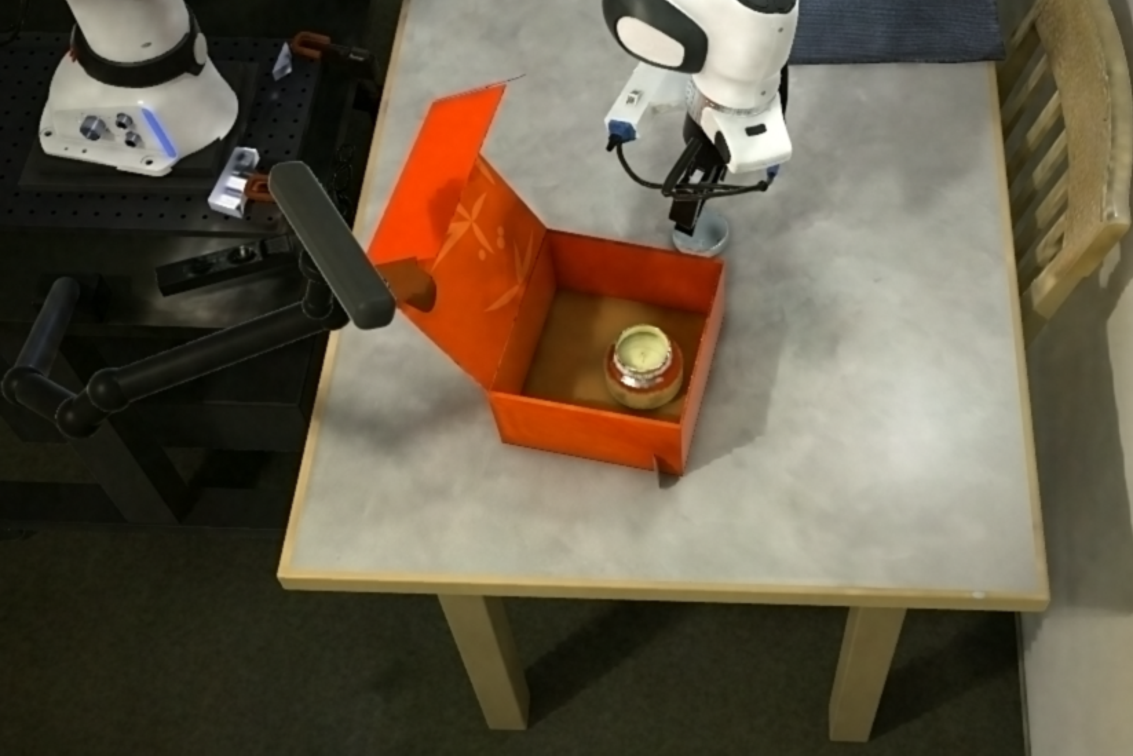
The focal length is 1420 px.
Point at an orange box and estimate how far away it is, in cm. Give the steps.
Pixel: (492, 305)
Edges: (407, 158), (695, 428)
Span in the image = sqrt((695 - 407)^2 + (428 - 158)^2) = 395 px
Actual span ≈ 37.7 cm
Depth = focal length * actual span / span in the image = 1420 * 37.7 / 395 = 135.5 cm
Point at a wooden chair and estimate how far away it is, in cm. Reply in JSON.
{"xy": [1099, 183], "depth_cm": 151.3}
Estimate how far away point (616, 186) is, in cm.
166.5
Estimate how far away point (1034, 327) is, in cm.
162.4
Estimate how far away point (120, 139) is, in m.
1.62
